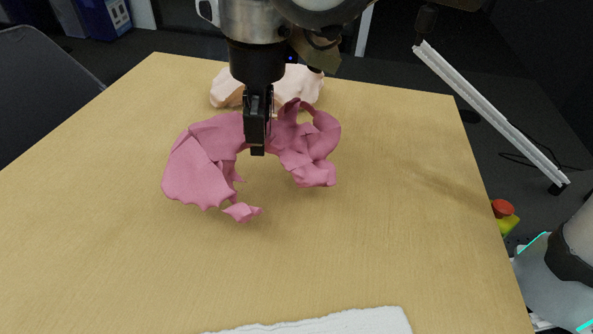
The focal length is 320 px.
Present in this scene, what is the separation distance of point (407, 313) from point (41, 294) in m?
0.500

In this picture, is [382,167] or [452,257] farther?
[382,167]

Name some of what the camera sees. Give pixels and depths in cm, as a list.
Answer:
- pink cloth (206, 157): 43.5 cm

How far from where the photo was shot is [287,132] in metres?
0.504

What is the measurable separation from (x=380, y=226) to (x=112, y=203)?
0.465 meters

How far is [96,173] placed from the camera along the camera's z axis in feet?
1.960

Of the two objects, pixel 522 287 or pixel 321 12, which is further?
pixel 522 287

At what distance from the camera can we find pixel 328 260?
492mm

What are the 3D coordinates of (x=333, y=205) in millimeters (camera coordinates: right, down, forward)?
(68, 69, 577)

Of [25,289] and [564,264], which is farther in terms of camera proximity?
[564,264]

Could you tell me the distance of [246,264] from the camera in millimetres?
479

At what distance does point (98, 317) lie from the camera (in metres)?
0.409

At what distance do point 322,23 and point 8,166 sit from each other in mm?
664

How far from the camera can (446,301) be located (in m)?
0.457

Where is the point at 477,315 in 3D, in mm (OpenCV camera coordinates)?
(255, 209, 443)

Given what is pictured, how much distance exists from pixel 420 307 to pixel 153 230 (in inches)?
16.68

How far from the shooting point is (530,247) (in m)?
0.596

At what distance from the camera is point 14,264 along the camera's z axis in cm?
45.5
